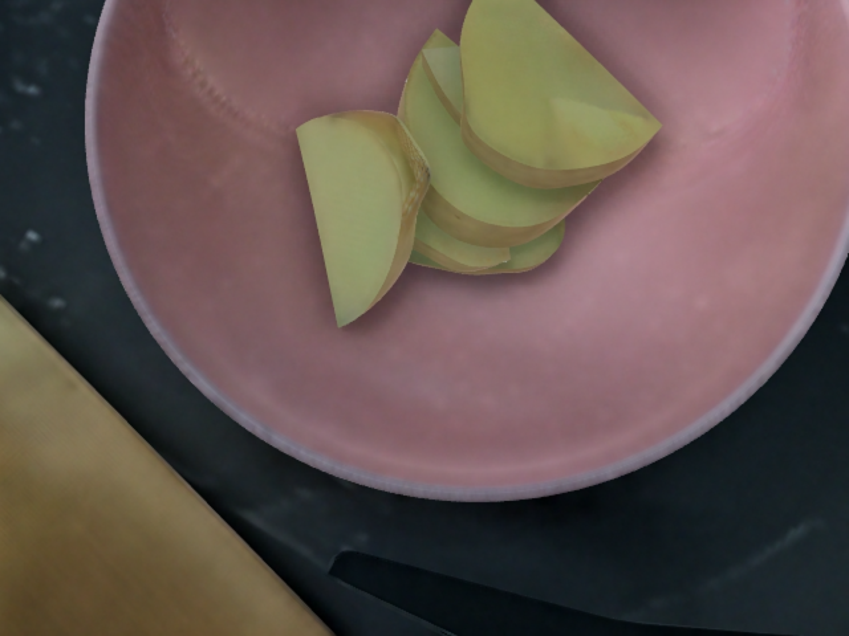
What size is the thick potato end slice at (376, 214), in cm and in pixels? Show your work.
Actual size ≈ 4.2 cm
Endpoints: (354, 110), (392, 286)
Apparent size = √((392 - 354)² + (286 - 110)²) = 180 px
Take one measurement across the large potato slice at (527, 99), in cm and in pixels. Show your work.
Actual size ≈ 4.7 cm
Endpoints: (461, 33), (605, 177)
Apparent size = √((605 - 461)² + (177 - 33)²) = 204 px
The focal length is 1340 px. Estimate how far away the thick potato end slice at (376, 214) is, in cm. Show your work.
Depth = focal length · actual size / apparent size = 1340 · 4.2 / 180 = 31.3 cm
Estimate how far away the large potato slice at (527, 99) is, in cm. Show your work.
Depth = focal length · actual size / apparent size = 1340 · 4.7 / 204 = 30.9 cm
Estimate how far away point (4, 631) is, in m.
0.303
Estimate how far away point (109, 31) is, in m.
0.259
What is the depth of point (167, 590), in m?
0.303
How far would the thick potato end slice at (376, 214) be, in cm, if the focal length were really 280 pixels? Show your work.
Depth = focal length · actual size / apparent size = 280 · 4.2 / 180 = 6.5 cm
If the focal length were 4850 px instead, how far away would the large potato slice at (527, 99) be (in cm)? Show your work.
Depth = focal length · actual size / apparent size = 4850 · 4.7 / 204 = 111.7 cm
